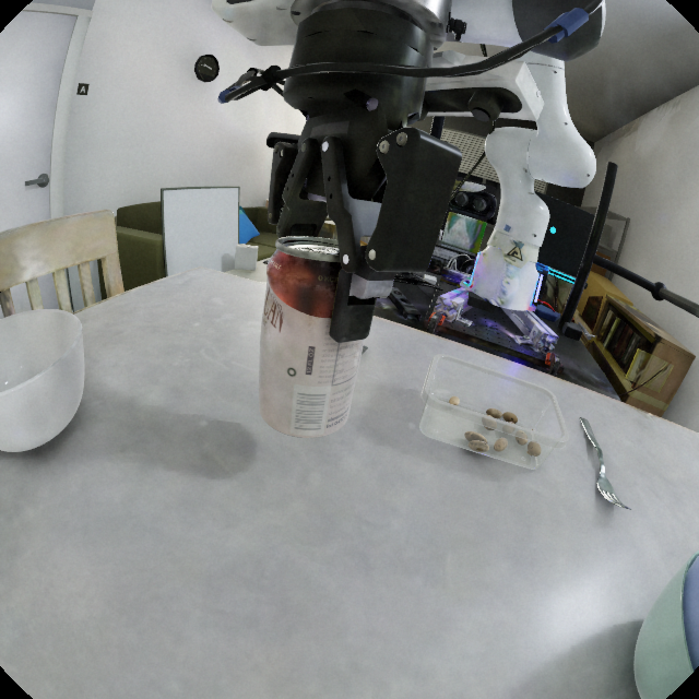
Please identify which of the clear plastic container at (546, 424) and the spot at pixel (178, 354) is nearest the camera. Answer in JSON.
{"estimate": "clear plastic container at (546, 424)"}
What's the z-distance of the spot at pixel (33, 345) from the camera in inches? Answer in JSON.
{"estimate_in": 9.0}
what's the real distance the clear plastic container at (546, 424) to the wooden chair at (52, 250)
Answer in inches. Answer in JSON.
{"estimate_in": 31.8}
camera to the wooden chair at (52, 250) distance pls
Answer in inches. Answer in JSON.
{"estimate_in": 15.7}
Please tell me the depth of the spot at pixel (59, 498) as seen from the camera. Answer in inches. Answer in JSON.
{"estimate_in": 6.1}
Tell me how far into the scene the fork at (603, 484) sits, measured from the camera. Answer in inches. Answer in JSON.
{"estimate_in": 10.3}
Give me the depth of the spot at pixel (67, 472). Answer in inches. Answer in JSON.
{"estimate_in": 6.9}
